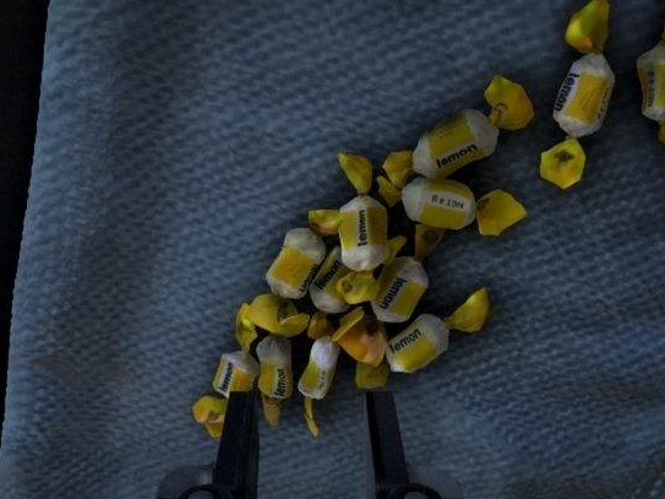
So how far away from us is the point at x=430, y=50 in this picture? 22.2 centimetres
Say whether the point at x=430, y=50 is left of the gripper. no
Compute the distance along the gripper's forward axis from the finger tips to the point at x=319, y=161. 8.7 centimetres
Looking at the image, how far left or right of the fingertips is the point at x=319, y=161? right: 0.3 centimetres
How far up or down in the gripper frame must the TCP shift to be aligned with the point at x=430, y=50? up: 8.2 centimetres
